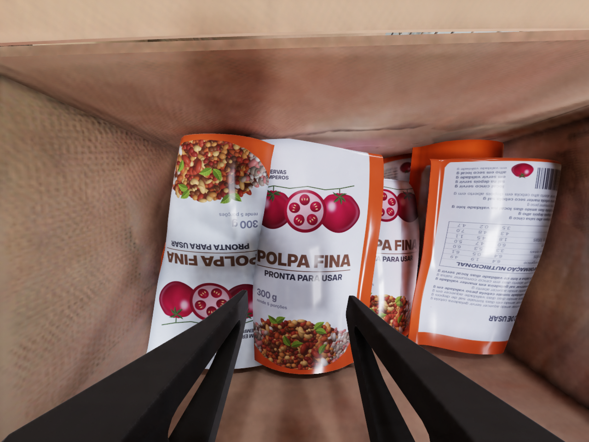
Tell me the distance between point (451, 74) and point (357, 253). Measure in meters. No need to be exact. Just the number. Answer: 0.11
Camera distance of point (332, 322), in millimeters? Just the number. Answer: 136
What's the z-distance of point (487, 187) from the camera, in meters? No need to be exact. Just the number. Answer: 0.13
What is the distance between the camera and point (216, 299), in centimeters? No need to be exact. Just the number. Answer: 14
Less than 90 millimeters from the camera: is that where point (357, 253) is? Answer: No
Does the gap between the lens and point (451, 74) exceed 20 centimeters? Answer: No
